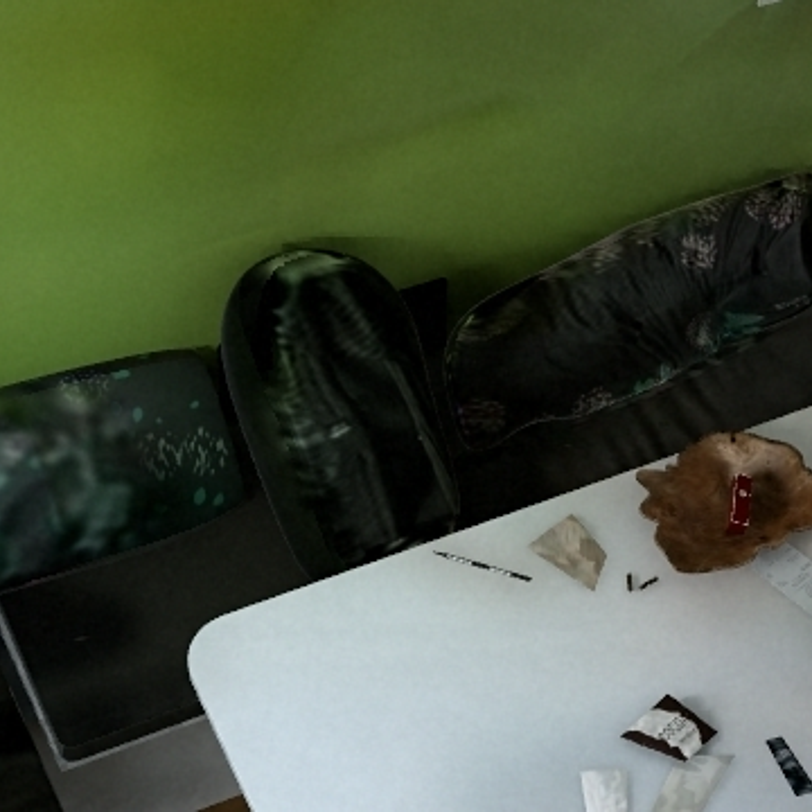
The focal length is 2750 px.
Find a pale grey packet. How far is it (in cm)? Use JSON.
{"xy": [689, 779], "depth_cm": 407.2}
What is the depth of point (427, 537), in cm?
448.4
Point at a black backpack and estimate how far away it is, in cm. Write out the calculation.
Pixel: (362, 465)
Opposite edges: (243, 435), (428, 374)
Size in the image = √((428 − 243)² + (435 − 374)²) = 195 px
True size ≈ 32.1 cm
Distance from the camera = focal length × true size ÷ size in the image = 2750 × 32.1 ÷ 195 = 452.7 cm
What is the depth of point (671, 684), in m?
4.19
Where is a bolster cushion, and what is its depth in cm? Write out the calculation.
Pixel: (790, 222)
Opposite edges: (610, 234), (678, 372)
Size in the image = √((678 − 610)² + (372 − 234)²) = 154 px
True size ≈ 27.2 cm
Distance from the camera = focal length × true size ÷ size in the image = 2750 × 27.2 ÷ 154 = 485.7 cm
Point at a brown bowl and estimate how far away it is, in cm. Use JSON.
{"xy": [691, 506], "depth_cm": 439.7}
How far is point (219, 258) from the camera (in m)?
4.57
